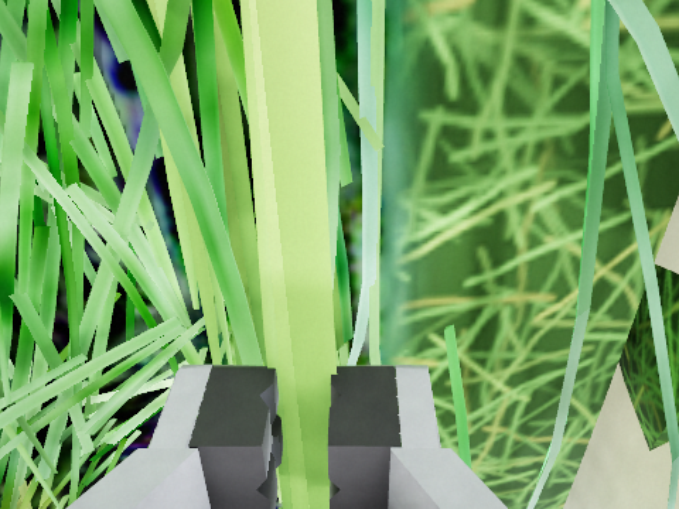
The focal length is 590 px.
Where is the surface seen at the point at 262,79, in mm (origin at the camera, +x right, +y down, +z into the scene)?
(-8, -19, 65)

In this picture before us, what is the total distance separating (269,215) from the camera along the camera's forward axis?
73 millimetres

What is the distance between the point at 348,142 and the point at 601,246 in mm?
96

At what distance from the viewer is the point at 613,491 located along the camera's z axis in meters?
0.264

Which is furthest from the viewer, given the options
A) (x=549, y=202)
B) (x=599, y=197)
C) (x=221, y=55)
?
(x=549, y=202)

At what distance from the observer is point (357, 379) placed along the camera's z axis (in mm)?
84

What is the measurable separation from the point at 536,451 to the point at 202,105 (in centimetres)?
20.3

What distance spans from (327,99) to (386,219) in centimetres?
7.1

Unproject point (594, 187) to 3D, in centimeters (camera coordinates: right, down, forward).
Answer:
(4.5, -1.2, 10.1)

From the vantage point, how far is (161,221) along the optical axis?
18.3 centimetres

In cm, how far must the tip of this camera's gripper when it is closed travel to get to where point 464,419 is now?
7.4

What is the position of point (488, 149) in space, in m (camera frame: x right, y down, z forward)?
(0.043, -0.031, 0.169)

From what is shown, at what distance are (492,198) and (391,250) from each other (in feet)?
0.116

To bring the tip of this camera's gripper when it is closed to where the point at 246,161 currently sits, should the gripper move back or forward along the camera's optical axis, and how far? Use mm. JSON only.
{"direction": "forward", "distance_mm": 66}

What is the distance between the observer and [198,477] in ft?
0.250

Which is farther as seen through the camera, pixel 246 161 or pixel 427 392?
pixel 246 161

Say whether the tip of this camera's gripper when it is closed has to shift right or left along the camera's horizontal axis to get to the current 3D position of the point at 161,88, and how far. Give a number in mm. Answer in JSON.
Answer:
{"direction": "left", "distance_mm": 35}

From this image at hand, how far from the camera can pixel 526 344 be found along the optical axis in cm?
21.3

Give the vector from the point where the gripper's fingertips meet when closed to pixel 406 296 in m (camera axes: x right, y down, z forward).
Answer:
(0.027, -0.008, 0.099)

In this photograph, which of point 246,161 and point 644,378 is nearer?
point 246,161

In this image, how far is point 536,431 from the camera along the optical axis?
243 millimetres

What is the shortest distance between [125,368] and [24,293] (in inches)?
1.57

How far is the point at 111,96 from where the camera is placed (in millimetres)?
159

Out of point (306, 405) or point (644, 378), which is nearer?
point (306, 405)

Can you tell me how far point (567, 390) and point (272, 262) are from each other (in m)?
0.080

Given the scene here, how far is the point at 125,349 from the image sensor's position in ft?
0.644

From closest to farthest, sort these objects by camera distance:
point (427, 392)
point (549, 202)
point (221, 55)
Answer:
point (427, 392)
point (221, 55)
point (549, 202)
